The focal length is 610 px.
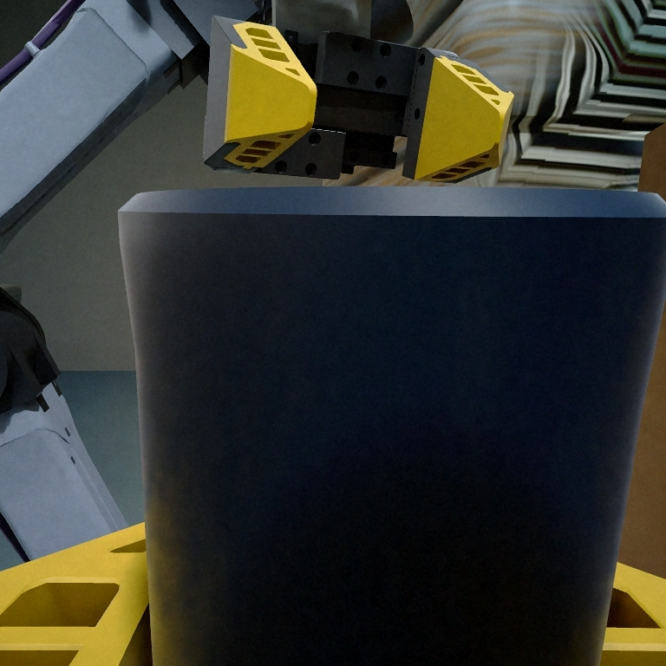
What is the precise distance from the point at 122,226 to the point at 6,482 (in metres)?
0.382

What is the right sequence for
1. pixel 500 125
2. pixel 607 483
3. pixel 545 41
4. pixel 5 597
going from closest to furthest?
pixel 607 483 → pixel 5 597 → pixel 500 125 → pixel 545 41

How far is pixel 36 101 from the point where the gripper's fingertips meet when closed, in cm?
33.1

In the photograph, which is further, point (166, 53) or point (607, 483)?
point (166, 53)

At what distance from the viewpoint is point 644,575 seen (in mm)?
74

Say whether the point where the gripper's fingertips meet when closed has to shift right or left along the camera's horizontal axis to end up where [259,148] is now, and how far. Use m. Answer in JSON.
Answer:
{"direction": "left", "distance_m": 0.029}

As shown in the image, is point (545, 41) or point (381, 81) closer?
point (381, 81)

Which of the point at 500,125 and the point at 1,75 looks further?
the point at 1,75

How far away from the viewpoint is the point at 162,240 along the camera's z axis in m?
0.029

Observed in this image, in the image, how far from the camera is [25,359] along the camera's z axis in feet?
1.177

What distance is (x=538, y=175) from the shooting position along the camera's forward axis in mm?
701

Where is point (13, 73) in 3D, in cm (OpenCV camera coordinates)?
(-18.3, -14.9, 35.1)

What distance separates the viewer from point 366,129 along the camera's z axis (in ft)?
1.046

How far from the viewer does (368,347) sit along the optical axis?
0.024m

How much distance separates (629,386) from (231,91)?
23.1 cm

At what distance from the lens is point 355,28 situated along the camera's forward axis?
1.030 feet

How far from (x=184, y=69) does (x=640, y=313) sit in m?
0.389

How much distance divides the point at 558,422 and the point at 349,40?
1.002 ft

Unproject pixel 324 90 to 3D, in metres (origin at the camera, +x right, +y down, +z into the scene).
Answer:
(-0.004, -0.120, 0.303)

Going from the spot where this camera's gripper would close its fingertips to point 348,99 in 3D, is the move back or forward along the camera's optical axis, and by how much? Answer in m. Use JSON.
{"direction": "forward", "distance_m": 0.213}

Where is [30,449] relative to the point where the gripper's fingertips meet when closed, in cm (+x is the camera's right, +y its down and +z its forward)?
(-17.6, 3.7, 26.3)

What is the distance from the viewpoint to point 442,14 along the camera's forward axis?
79.4 centimetres

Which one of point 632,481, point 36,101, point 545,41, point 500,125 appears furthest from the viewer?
point 545,41

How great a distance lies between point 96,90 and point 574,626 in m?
0.374

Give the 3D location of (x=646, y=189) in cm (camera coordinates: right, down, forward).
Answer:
(16.7, -7.6, 32.6)

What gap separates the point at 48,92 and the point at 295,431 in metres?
0.374

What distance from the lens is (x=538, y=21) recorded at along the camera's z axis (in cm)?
66.2
